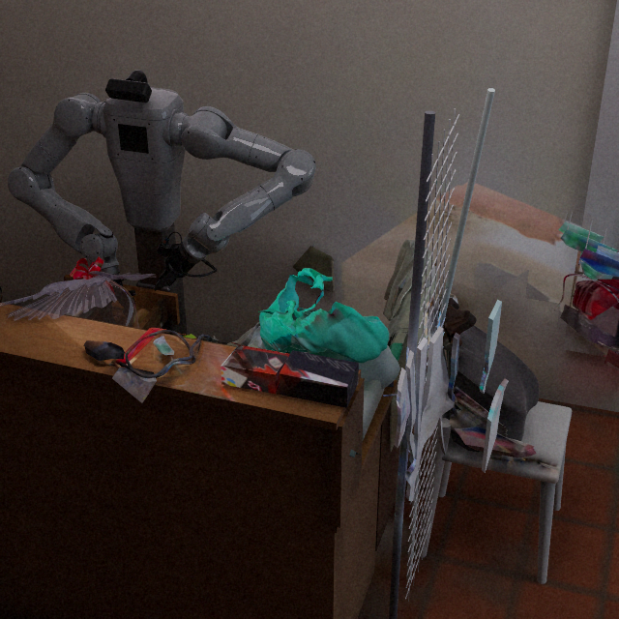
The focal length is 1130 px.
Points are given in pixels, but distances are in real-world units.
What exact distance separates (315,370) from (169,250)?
874mm

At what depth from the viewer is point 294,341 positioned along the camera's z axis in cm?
275.7

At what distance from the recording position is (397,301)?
3.579 meters

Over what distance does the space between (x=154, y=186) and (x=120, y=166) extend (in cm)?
11.4

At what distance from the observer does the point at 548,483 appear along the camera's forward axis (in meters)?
3.161

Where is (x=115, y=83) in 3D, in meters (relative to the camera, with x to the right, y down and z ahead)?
(-0.545, -0.634, 3.165)

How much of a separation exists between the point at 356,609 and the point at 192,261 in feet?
3.590

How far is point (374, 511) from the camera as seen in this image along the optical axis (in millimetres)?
3225

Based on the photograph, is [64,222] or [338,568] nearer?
[338,568]

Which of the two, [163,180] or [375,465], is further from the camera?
[163,180]

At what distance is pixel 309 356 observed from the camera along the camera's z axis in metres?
2.519

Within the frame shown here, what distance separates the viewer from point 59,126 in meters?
3.312

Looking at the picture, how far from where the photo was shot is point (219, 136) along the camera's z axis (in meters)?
3.184

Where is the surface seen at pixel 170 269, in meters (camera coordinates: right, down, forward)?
(-0.393, -0.114, 3.193)

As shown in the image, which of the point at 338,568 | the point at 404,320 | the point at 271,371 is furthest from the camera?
the point at 404,320

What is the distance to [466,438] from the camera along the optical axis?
10.256 ft

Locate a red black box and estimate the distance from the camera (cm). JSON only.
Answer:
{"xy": [246, 375], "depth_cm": 249.7}

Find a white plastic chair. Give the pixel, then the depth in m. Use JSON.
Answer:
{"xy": [553, 418], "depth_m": 3.349}

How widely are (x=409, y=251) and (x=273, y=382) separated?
1278mm

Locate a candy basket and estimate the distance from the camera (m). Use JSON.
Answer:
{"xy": [100, 306], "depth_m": 2.784}
